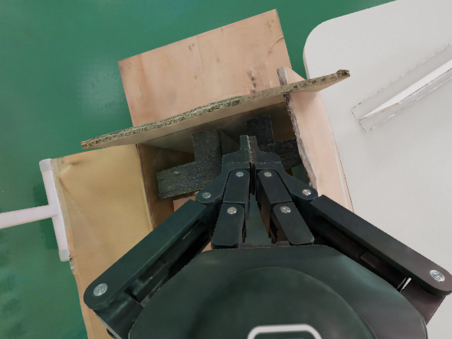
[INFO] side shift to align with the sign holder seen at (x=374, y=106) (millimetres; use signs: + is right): 214
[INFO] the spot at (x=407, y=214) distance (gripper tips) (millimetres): 340
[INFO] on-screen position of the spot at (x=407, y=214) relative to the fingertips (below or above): below
